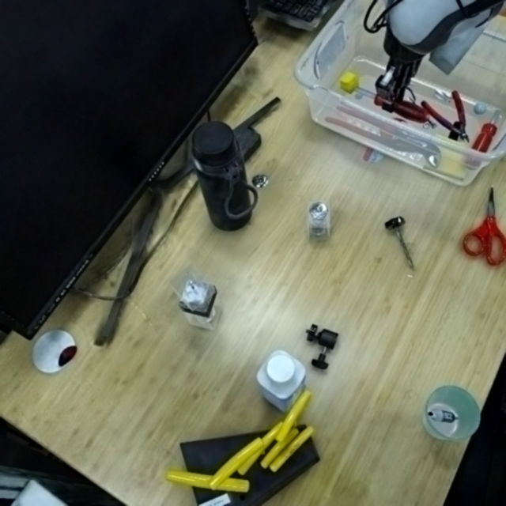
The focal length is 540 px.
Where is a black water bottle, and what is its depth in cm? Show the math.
Position in the image: (237, 205)
Endpoints: (201, 191), (246, 177)
Size in the image = √((246 − 201)² + (191 − 177)²) = 47 px
Real size ≈ 7.9 cm
Depth = focal length × real size ÷ size in the image = 540 × 7.9 ÷ 47 = 90.8 cm
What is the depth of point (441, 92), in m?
1.101
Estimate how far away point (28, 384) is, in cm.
91.7
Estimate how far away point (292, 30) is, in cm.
122.4
